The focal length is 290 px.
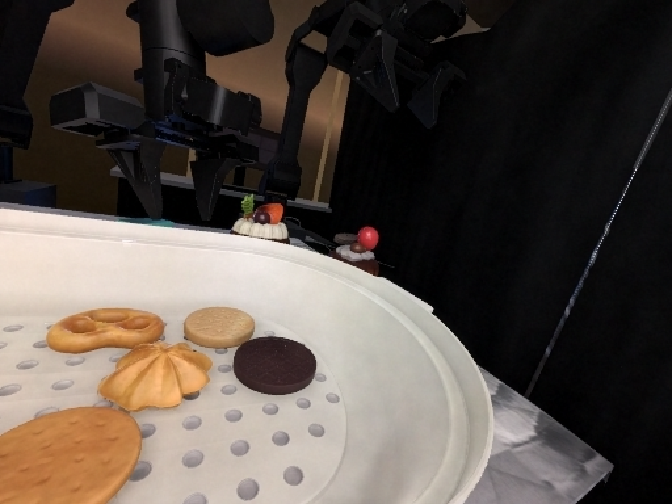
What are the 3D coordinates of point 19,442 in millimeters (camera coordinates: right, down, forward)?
(-98, 59, 90)

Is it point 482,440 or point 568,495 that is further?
point 568,495

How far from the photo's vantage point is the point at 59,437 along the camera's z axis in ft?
0.309

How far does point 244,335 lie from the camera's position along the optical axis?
174 mm

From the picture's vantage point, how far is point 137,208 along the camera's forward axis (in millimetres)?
1739

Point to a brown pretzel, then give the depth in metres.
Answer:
(125,331), 0.150 metres

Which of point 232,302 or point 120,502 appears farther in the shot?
point 232,302

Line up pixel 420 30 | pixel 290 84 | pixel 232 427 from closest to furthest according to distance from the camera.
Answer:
1. pixel 232 427
2. pixel 420 30
3. pixel 290 84

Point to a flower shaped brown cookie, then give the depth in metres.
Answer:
[166,381], 0.123 metres

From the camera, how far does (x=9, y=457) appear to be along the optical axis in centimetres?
8.6

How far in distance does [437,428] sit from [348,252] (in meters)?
0.189

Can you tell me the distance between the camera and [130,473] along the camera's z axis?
9.1 centimetres

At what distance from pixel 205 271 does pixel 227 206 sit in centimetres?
193.5

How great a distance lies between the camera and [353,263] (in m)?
0.278

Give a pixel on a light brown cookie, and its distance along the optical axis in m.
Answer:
(236, 330), 0.175 m

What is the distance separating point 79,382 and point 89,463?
4.9 centimetres

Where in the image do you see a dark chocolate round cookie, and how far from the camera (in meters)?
(256, 362), 0.152 meters

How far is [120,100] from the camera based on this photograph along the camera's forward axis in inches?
8.76

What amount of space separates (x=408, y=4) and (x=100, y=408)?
1.424ft

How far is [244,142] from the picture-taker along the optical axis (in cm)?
34.5

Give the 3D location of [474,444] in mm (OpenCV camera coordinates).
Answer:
(38, 53, 80)
